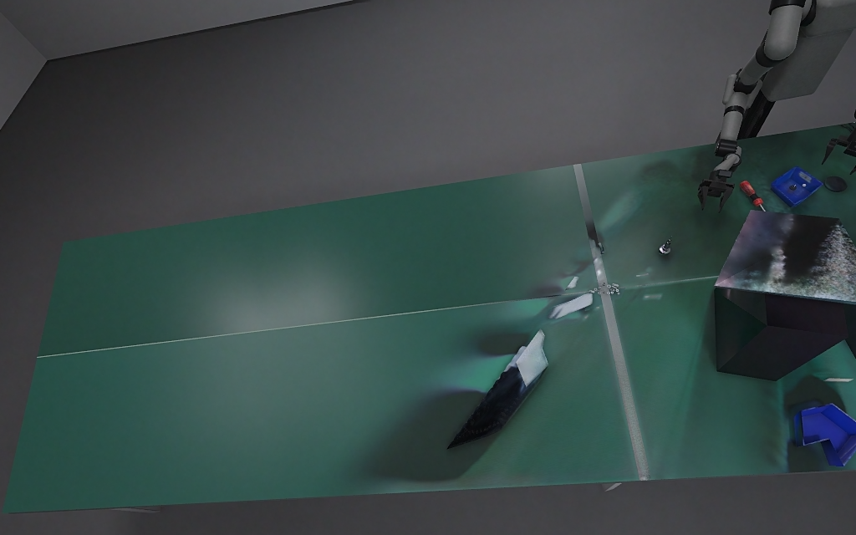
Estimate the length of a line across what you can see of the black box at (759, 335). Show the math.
Real size ≈ 34.0 cm
Edges: (715, 330), (834, 345)
Size in the image = √((834 - 715)² + (345 - 330)²) = 120 px
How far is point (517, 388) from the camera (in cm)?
152.6
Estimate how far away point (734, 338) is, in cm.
137.1
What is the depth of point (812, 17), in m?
1.48
